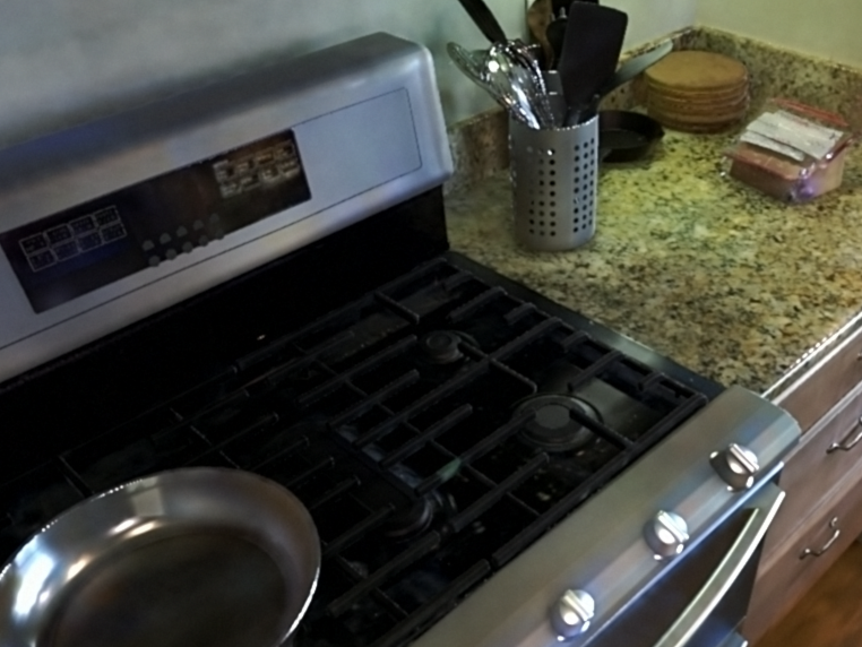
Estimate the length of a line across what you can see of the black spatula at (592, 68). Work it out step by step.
True size ≈ 7.5 cm
Opposite edges: (560, 62), (615, 73)
Apparent size = √((615 - 560)² + (73 - 62)²) = 56 px
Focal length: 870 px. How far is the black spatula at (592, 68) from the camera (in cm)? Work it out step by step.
Depth = focal length × true size / apparent size = 870 × 7.5 / 56 = 116.5 cm
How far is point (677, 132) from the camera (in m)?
1.54
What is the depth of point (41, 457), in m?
0.93
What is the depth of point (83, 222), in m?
0.85
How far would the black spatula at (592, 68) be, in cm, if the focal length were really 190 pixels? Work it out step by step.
Depth = focal length × true size / apparent size = 190 × 7.5 / 56 = 25.4 cm
